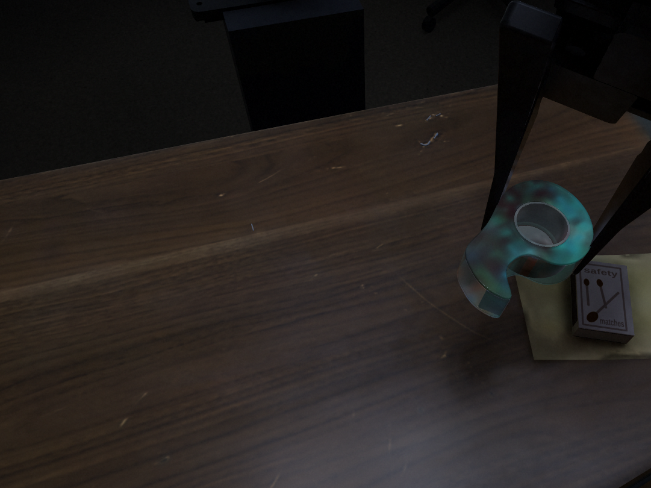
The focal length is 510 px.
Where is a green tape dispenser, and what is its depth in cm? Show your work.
Position in the image: (534, 245)
Opposite edges: (487, 223), (563, 280)
Apparent span = √((563 − 487)² + (280 − 223)²) = 95 px
True span ≈ 5.0 cm
Distance = focal length × true span / apparent span = 510 × 5.0 / 95 = 26.8 cm
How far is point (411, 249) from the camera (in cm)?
37.2
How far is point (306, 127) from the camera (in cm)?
43.6
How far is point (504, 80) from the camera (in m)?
0.216
